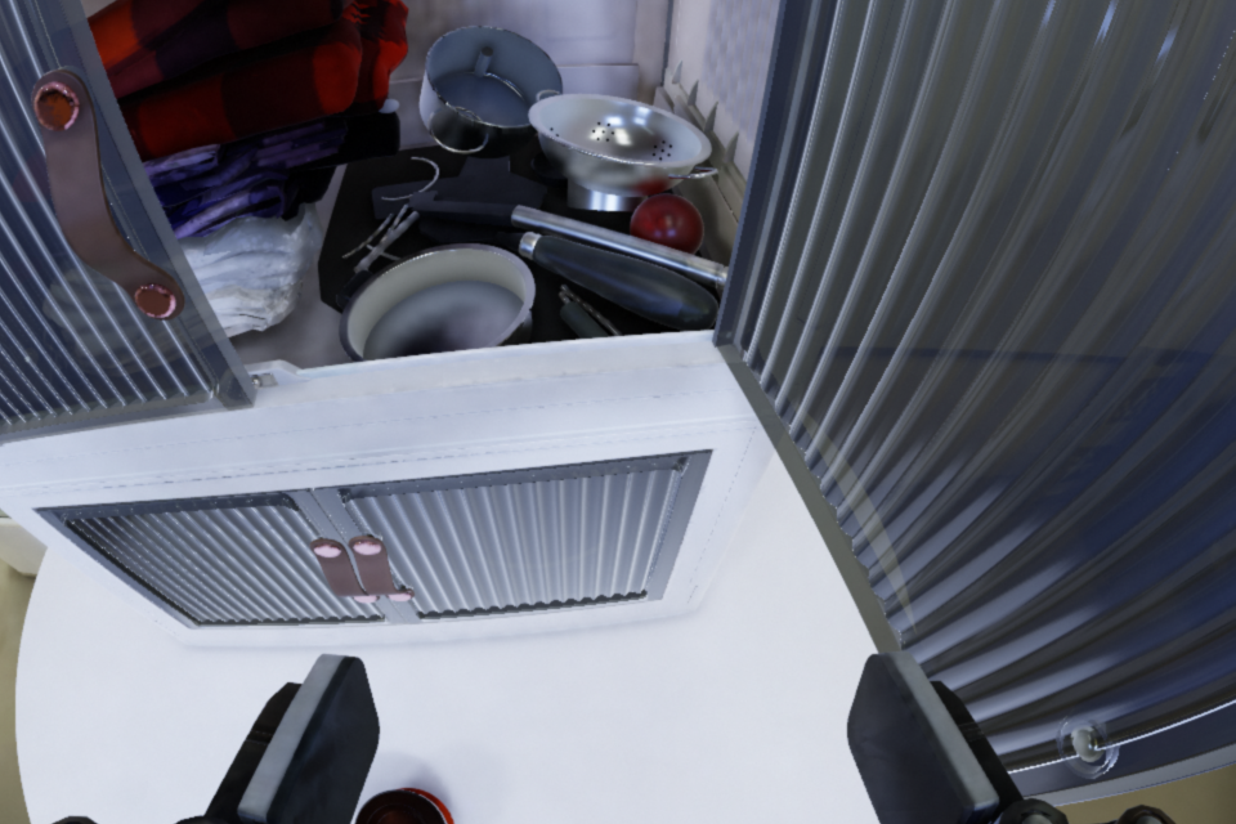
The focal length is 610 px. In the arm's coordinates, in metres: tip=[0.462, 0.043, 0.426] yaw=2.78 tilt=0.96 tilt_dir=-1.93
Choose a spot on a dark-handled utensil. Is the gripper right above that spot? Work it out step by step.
Dark-handled utensil: at (668, 296)
Where the gripper would land: (583, 778)
Offset right in the picture ≈ 0.035 m
Offset up in the picture ≈ 0.179 m
Picture right, in the arm's axes = (cos(yaw), sin(yaw)) = (cos(2.78), sin(2.78)) = (-0.935, 0.354)
Picture up, in the arm's axes = (-sin(yaw), cos(yaw)) = (-0.354, -0.935)
Move = offset right × picture right + offset up × picture up = 0.035 × (-0.935, 0.354) + 0.179 × (-0.354, -0.935) = (-0.096, -0.155) m
Target = tip + move = (0.462, 0.043) + (-0.096, -0.155) = (0.366, -0.112) m
Length of the move = √((-0.096)² + (-0.155)²) = 0.182 m
Lined up (within 0.02 m)? 0.182 ≥ 0.02, so no
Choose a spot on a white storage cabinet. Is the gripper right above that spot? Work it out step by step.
White storage cabinet: at (415, 554)
Where the gripper would land: (583, 778)
Offset right in the picture ≈ -0.104 m
Offset up in the picture ≈ 0.119 m
Picture right, in the arm's axes = (cos(yaw), sin(yaw)) = (cos(2.78), sin(2.78)) = (-0.935, 0.354)
Picture up, in the arm's axes = (-sin(yaw), cos(yaw)) = (-0.354, -0.935)
Move = offset right × picture right + offset up × picture up = -0.104 × (-0.935, 0.354) + 0.119 × (-0.354, -0.935) = (0.055, -0.148) m
Target = tip + move = (0.462, 0.043) + (0.055, -0.148) = (0.517, -0.105) m
Length of the move = √(0.055² + (-0.148)²) = 0.158 m
Lined up (within 0.02 m)? 0.158 ≥ 0.02, so no
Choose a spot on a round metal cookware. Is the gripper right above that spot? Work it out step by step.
Round metal cookware: at (477, 66)
Where the gripper would land: (583, 778)
Offset right in the picture ≈ -0.073 m
Offset up in the picture ≈ 0.368 m
Picture right, in the arm's axes = (cos(yaw), sin(yaw)) = (cos(2.78), sin(2.78)) = (-0.935, 0.354)
Picture up, in the arm's axes = (-sin(yaw), cos(yaw)) = (-0.354, -0.935)
Move = offset right × picture right + offset up × picture up = -0.073 × (-0.935, 0.354) + 0.368 × (-0.354, -0.935) = (-0.062, -0.370) m
Target = tip + move = (0.462, 0.043) + (-0.062, -0.370) = (0.400, -0.327) m
Length of the move = √((-0.062)² + (-0.370)²) = 0.375 m
Lined up (within 0.02 m)? 0.375 ≥ 0.02, so no
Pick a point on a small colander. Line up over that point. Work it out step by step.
Small colander: at (612, 157)
Where the gripper would land: (583, 778)
Offset right in the picture ≈ 0.009 m
Offset up in the picture ≈ 0.236 m
Picture right, in the arm's axes = (cos(yaw), sin(yaw)) = (cos(2.78), sin(2.78)) = (-0.935, 0.354)
Picture up, in the arm's axes = (-sin(yaw), cos(yaw)) = (-0.354, -0.935)
Move = offset right × picture right + offset up × picture up = 0.009 × (-0.935, 0.354) + 0.236 × (-0.354, -0.935) = (-0.092, -0.217) m
Target = tip + move = (0.462, 0.043) + (-0.092, -0.217) = (0.370, -0.174) m
Length of the move = √((-0.092)² + (-0.217)²) = 0.236 m
Lined up before moving (within 0.02 m)? 0.236 ≥ 0.02, so no
